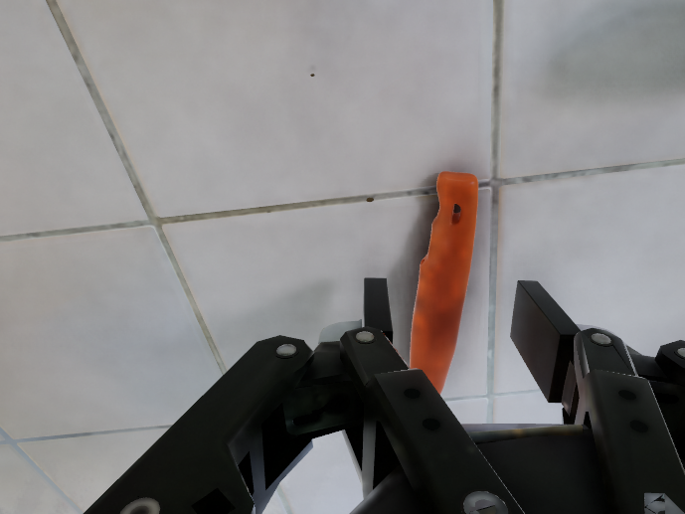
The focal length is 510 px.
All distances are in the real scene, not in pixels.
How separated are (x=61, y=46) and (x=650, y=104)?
16.4cm

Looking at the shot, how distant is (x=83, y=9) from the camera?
0.132 meters

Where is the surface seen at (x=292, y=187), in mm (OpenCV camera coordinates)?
(-15, -22, 163)

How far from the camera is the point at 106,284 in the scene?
19.1cm

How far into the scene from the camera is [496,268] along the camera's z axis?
0.182 metres

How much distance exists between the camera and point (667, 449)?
80mm

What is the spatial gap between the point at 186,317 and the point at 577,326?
13.9 centimetres

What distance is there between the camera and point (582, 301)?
190mm

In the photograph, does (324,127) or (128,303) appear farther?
(128,303)

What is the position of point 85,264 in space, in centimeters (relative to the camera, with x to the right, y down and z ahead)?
(-8.9, 0.2, 18.6)

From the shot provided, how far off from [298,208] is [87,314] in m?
0.095

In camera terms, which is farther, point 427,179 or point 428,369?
point 428,369

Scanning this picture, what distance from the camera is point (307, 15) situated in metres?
0.130

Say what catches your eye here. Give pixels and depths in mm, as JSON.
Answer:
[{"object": "orange handled slotted spatula", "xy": [438, 326], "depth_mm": 180}]

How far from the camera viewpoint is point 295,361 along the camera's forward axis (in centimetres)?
11.4

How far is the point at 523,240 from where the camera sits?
6.80 inches

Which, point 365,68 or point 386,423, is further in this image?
point 365,68

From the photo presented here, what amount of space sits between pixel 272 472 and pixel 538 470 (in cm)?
5.7
